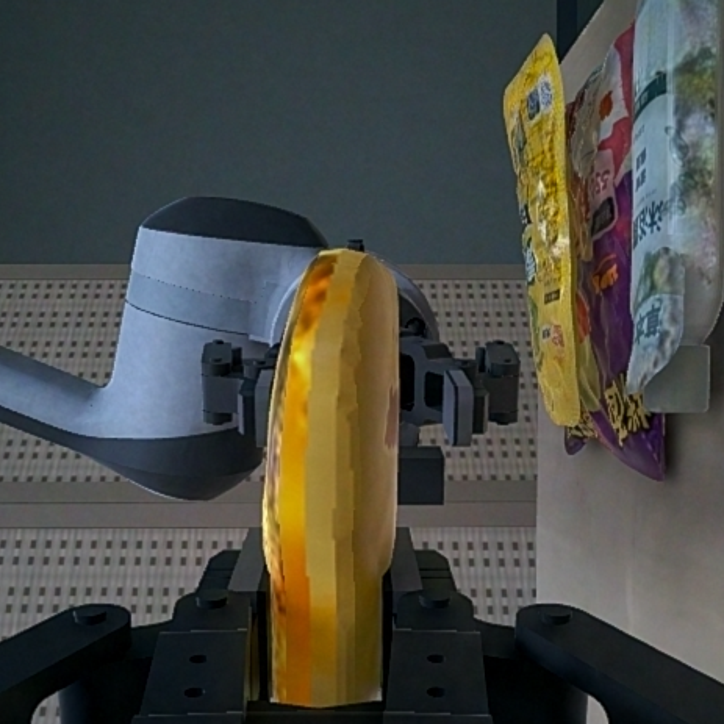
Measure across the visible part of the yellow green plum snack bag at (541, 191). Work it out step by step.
Actual size ≈ 24.1 cm
Endpoints: (529, 56), (564, 425)
Apparent size = √((564 − 529)² + (425 − 56)²) = 371 px
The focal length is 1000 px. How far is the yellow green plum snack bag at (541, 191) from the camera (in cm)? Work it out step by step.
Depth = focal length × actual size / apparent size = 1000 × 24.1 / 371 = 65.0 cm
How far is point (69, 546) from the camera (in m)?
1.271
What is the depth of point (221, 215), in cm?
56.1
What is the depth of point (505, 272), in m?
1.574
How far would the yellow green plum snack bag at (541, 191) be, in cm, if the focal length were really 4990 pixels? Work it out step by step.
Depth = focal length × actual size / apparent size = 4990 × 24.1 / 371 = 324.1 cm
